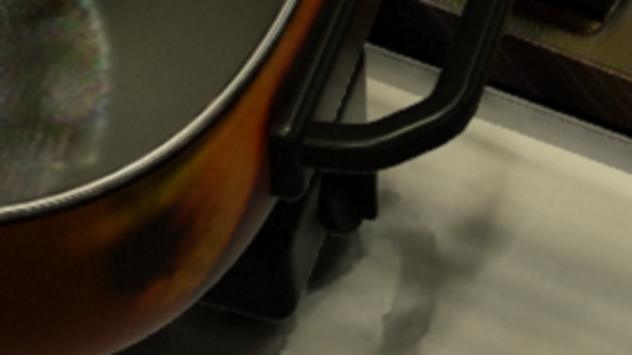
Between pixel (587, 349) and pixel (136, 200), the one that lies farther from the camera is pixel (587, 349).
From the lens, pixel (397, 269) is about 27.9 inches away.
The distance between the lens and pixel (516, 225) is 28.3 inches.
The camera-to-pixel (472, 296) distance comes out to 27.6 inches.
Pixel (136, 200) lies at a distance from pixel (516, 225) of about 8.2 inches.
